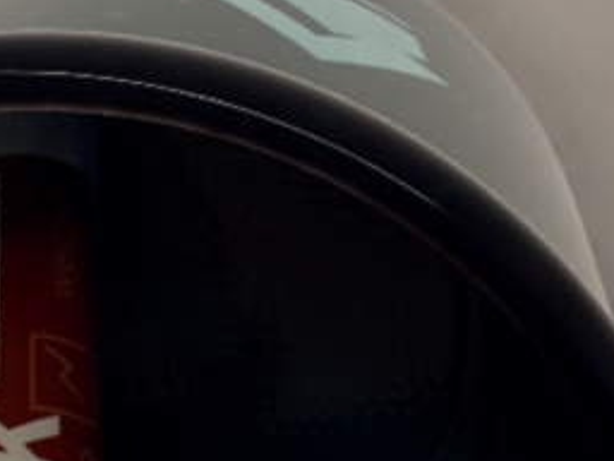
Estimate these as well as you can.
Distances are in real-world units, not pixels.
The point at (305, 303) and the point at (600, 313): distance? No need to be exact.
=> approx. 3 in
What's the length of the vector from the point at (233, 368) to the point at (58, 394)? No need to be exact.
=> approx. 2 in
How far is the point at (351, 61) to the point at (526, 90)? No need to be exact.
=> approx. 3 in
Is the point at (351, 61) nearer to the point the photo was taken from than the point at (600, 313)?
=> no
